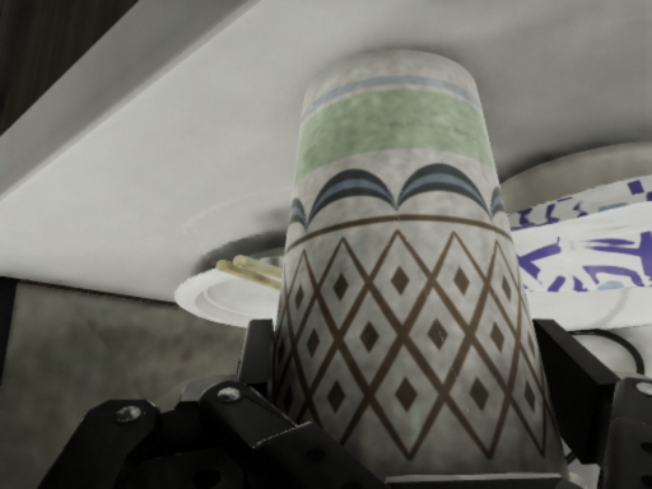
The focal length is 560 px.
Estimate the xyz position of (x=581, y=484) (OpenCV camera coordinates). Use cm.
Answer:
(5.6, 5.3, 12.4)

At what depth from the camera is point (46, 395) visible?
1.244ft

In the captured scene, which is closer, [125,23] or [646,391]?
[646,391]

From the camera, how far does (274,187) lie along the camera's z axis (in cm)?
24.9

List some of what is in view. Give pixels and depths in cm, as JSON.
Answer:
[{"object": "wooden sticks", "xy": [270, 269], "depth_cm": 27.9}]

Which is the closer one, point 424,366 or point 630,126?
point 424,366

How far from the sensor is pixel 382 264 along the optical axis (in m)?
0.130

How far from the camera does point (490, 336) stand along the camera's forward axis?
12.5 centimetres

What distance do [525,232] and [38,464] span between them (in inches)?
13.16

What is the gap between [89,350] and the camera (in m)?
0.406

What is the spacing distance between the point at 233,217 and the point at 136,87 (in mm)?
112

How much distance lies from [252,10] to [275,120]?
0.054 meters

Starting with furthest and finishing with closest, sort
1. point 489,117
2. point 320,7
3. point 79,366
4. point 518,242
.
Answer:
point 79,366
point 518,242
point 489,117
point 320,7

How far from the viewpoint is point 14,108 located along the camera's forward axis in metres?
0.348

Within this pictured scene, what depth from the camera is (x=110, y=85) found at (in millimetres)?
192

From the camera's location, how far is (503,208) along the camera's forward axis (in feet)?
0.501

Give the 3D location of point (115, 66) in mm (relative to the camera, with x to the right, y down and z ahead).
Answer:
(-72, -61, 193)

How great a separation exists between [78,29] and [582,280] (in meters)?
0.298
